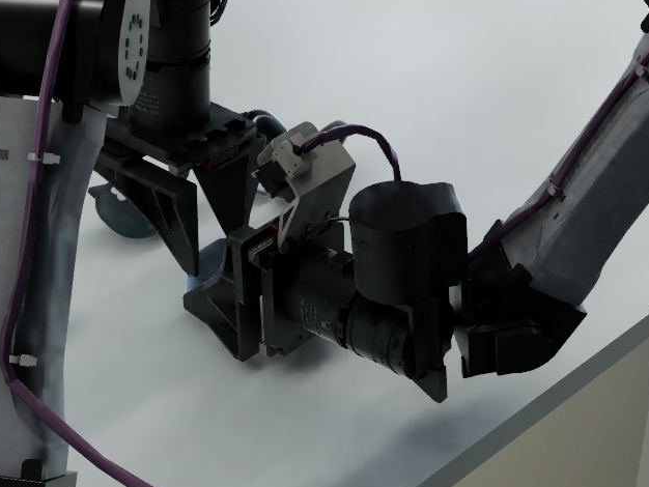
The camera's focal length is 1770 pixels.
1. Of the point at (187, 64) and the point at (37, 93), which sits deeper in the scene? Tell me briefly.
The point at (187, 64) is farther.
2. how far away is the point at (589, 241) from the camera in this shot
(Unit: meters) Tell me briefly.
Close to 1.125 m.
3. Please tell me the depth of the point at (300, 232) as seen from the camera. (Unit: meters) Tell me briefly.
Somewhere near 1.188 m.
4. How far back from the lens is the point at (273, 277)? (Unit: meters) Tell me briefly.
It's 1.179 m away.
